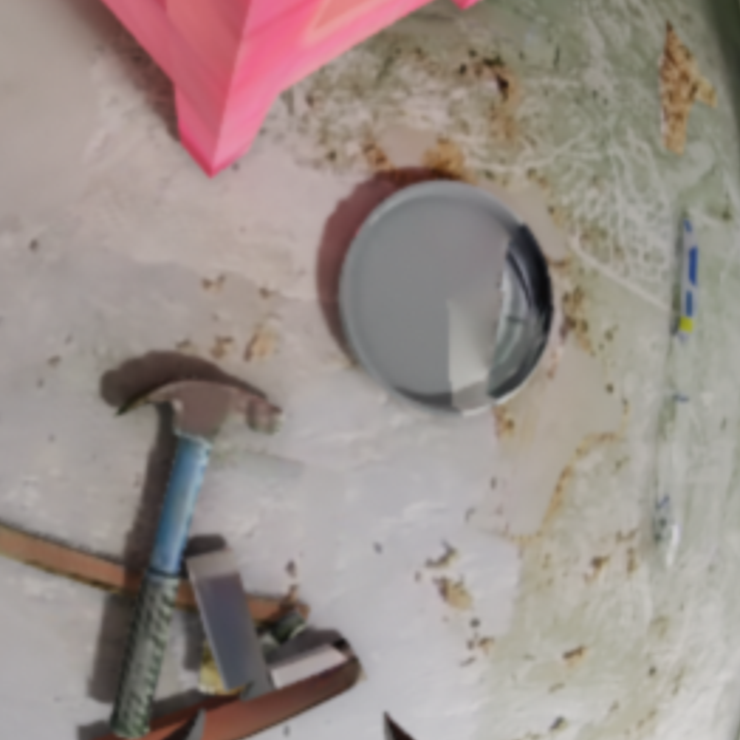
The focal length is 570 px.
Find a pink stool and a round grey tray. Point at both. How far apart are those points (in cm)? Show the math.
Pink stool: pixel (230, 4), depth ≈ 19.5 cm
Round grey tray: pixel (487, 281), depth ≈ 43.1 cm
Offset across the image ≈ 19.2 cm
Depth offset = 43.1 - 19.5 = 23.6 cm
Total distance = √(offset across the image² + depth offset²) = √(19.2² + 23.6²) = 30.4 cm
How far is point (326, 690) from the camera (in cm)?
36.8
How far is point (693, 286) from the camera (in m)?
0.487
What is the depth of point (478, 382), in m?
0.424
